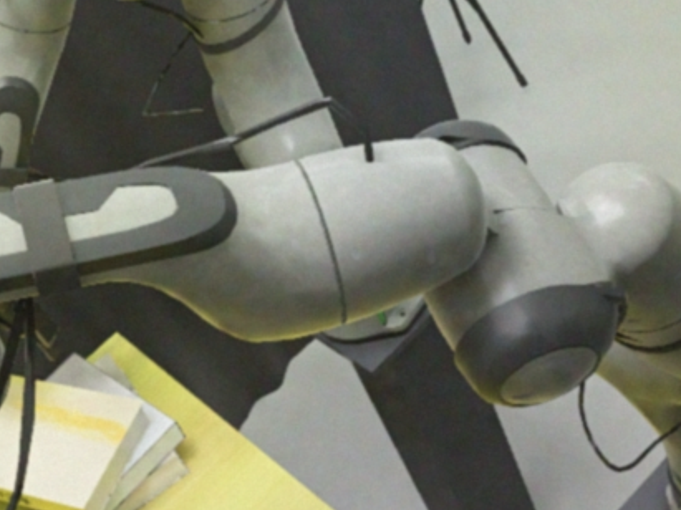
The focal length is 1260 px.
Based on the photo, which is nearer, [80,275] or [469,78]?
[80,275]

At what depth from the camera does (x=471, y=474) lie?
2.038 meters

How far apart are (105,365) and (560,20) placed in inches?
72.84

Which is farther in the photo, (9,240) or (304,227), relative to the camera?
(304,227)

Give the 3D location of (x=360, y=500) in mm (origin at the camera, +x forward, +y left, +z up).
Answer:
(2453, -39, -483)

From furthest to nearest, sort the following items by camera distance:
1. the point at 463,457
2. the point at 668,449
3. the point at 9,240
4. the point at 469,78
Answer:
the point at 469,78 > the point at 463,457 > the point at 668,449 > the point at 9,240

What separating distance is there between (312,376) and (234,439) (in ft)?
3.370

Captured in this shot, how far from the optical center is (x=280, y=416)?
8.728 feet

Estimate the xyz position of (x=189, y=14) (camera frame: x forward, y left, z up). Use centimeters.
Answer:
(138.6, 16.6, 26.5)

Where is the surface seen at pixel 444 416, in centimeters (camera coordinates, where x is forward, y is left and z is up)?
(192.3, -16.0, -24.7)

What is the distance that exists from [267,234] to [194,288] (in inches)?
2.14

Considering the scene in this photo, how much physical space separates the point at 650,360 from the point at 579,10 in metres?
2.356

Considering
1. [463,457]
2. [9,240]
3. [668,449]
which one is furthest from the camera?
[463,457]

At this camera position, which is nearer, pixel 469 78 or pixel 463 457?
pixel 463 457

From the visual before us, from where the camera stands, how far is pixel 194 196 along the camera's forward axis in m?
0.725

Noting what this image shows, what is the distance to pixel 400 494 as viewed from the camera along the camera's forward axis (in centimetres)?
243.4

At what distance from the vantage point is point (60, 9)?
133.2 centimetres

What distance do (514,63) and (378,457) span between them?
108.0 centimetres

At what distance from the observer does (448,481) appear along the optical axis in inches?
78.78

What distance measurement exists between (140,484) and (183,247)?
98.2 centimetres

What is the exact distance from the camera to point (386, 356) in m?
1.692

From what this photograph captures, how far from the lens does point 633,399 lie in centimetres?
115.4

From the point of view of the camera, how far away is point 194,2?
53.60 inches
